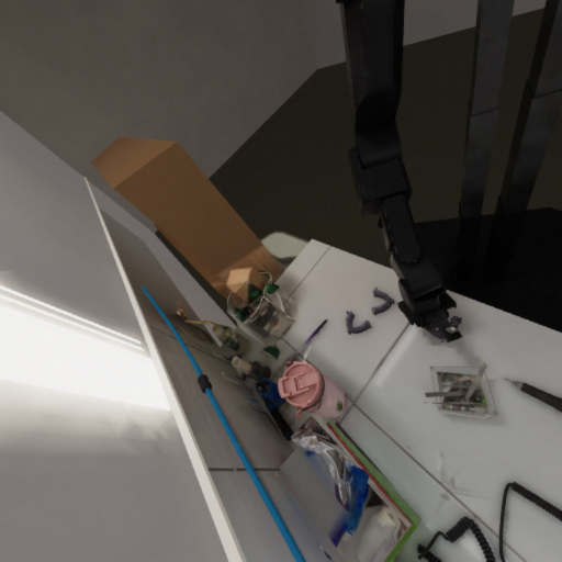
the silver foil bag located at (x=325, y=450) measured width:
6 centimetres.
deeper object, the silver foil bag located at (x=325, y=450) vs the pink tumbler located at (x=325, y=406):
The pink tumbler.
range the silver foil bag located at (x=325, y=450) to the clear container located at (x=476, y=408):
34 centimetres.
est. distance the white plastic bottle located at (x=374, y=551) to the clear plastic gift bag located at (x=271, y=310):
54 centimetres.
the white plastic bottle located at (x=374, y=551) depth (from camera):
36 centimetres.
